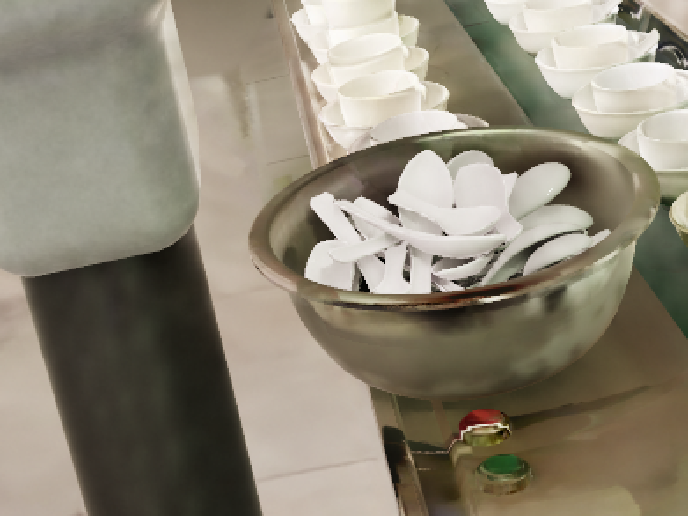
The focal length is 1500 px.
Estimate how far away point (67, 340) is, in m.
1.041
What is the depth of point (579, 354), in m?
0.876
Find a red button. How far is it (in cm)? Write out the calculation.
Location: (495, 432)
Edge pixels: (459, 427), (512, 427)
Apparent size = 512 − 459 = 53 px
Real size ≈ 2.9 cm
Distance from the camera = focal length × real size ÷ apparent size = 1500 × 2.9 ÷ 53 = 82.1 cm
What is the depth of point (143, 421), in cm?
105.3
